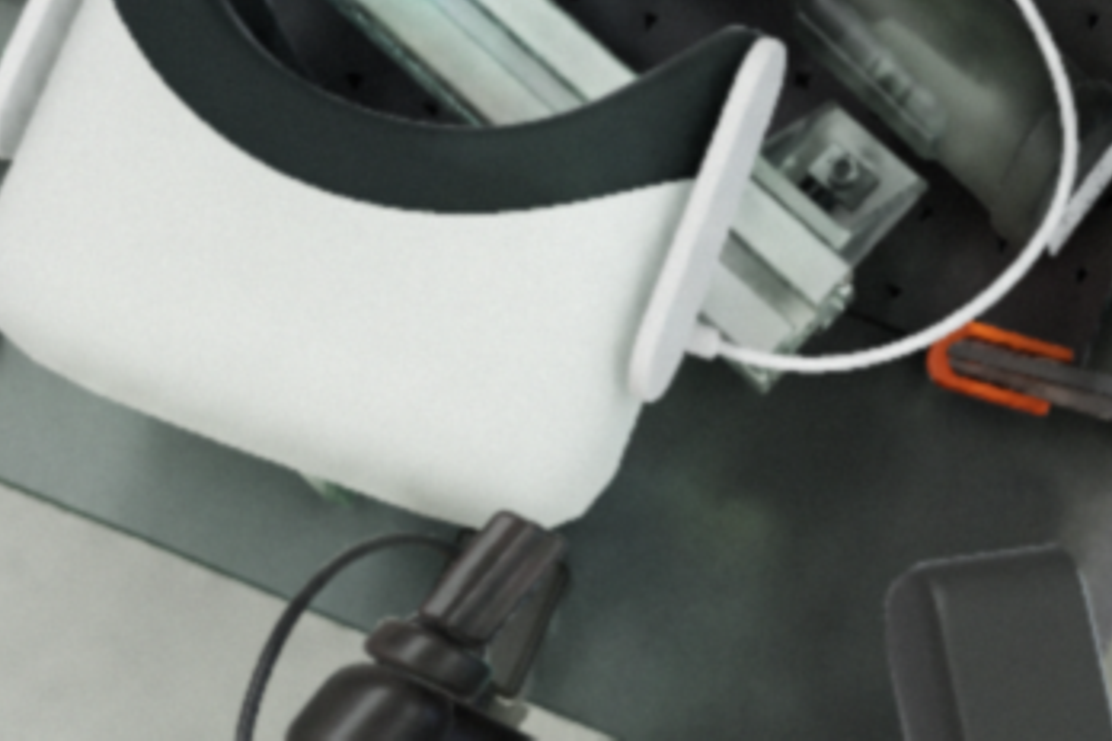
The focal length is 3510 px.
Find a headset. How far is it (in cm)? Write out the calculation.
Position in the image: (579, 285)
Edges: (0, 59), (699, 312)
Apparent size = sqrt((699 - 0)^2 + (312 - 59)^2) = 743 px
Physical size: about 20.0 cm
Distance from the camera = focal length * physical size / apparent size = 3510 * 20.0 / 743 = 94.5 cm
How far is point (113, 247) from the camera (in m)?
0.908
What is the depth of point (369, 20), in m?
1.042
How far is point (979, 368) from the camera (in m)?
1.037
